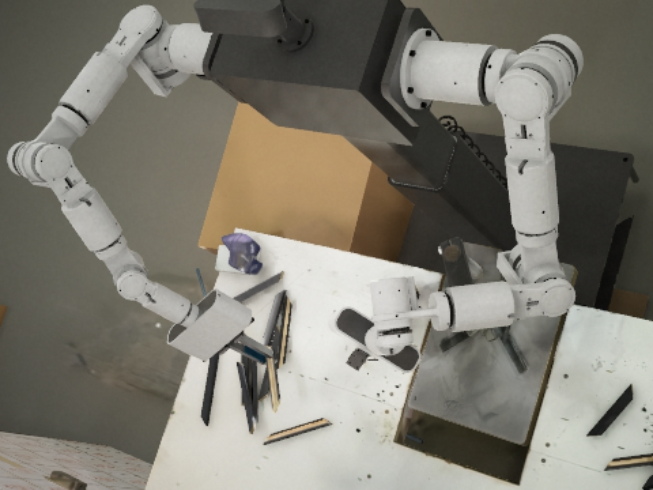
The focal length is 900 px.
For my depth test, please say which of pixel 295,411 and pixel 49,478 is the farther object. -> pixel 49,478
Pixel 521,432 vs pixel 493,234, which is nearer the lens? -> pixel 521,432
Distance of pixel 649,66 from the lens? Use m. -> 2.71 m
I want the one farther from the camera, pixel 114,472 or pixel 222,346. -> pixel 114,472
